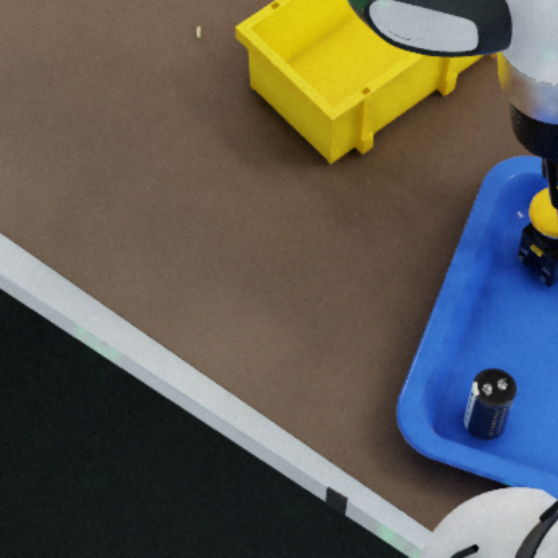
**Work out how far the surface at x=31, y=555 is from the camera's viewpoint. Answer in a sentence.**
Its depth is about 231 centimeters.

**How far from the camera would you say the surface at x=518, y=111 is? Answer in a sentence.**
I'd say 144 centimeters.

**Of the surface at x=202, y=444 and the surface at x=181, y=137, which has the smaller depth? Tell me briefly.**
Closer: the surface at x=181, y=137

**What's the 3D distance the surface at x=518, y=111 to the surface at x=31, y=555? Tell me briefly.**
Around 105 centimeters, point to point.

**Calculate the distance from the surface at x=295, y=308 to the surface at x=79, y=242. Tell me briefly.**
Best guess: 17 centimeters.

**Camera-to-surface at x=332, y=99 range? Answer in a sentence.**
The camera is 170 centimeters from the surface at x=332, y=99.

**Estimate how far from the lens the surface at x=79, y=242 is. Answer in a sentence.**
The depth is 163 centimeters.

